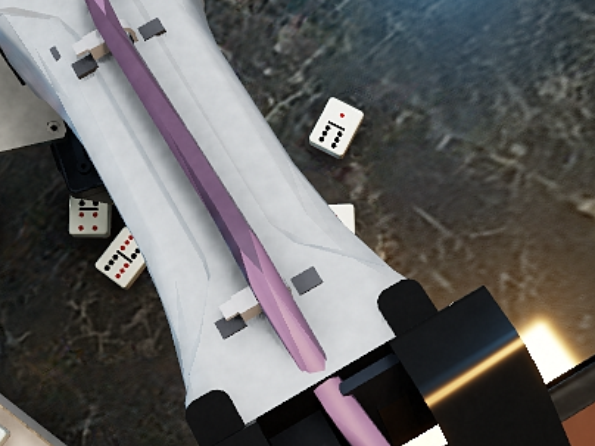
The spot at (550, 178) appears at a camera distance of 29 in.
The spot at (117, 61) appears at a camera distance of 13 in.
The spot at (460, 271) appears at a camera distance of 29 in.
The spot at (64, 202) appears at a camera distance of 29 in.
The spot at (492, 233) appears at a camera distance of 29 in.
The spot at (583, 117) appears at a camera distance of 29 in.
